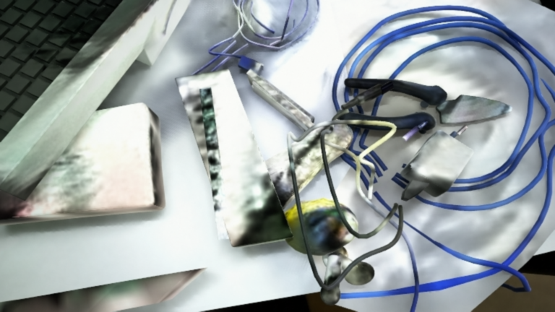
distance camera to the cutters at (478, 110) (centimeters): 37.0
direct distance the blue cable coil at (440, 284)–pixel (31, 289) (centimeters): 38.4
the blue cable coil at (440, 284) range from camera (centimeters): 33.7
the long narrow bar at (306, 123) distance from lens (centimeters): 35.7
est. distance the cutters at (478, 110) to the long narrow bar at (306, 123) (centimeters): 17.4
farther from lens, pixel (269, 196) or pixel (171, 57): pixel (171, 57)
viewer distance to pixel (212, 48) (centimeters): 39.2
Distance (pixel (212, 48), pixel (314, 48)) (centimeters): 11.0
